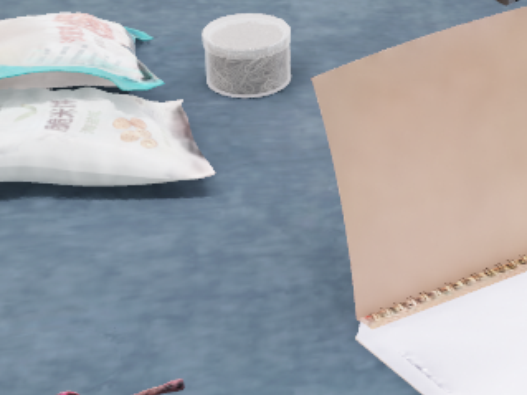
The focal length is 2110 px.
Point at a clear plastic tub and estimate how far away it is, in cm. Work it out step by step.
Position in the image: (253, 80)
Edge pixels: (206, 74), (290, 71)
Apparent size = √((290 − 206)² + (74 − 71)²) = 84 px
Real size ≈ 6.0 cm
Depth = focal length × real size / apparent size = 2110 × 6.0 / 84 = 150.7 cm
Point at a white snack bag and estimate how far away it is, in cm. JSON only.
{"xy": [94, 126], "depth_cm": 137.3}
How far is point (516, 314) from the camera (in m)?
1.222
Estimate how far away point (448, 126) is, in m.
1.240
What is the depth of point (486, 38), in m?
1.250
